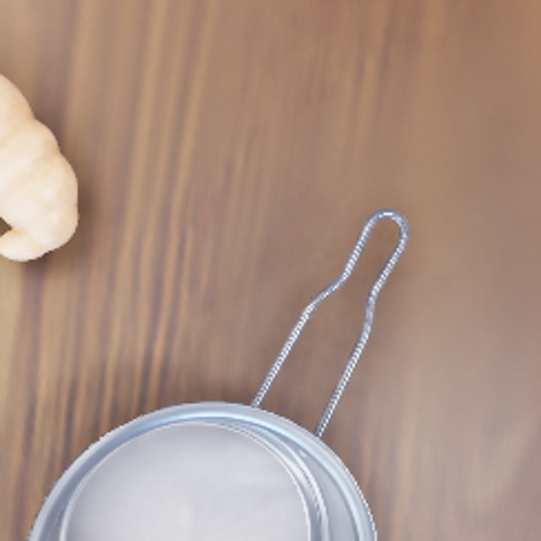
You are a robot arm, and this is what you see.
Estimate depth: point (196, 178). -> The distance between the lens and point (196, 178) is 8.7 in.
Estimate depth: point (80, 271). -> The distance between the lens and point (80, 271) is 8.3 in.
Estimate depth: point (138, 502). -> The distance between the lens and point (138, 502) is 8.4 in.
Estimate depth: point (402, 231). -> The distance between the lens and point (402, 231) is 8.1 in.
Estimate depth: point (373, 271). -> The distance between the lens and point (373, 271) is 9.3 in.
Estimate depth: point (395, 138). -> The distance between the lens and point (395, 138) is 9.4 in.
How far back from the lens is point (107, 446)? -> The camera sees point (107, 446) at a depth of 7.2 in.
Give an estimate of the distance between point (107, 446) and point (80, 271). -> The vector from point (107, 446) to point (80, 271) has a length of 2.2 in.
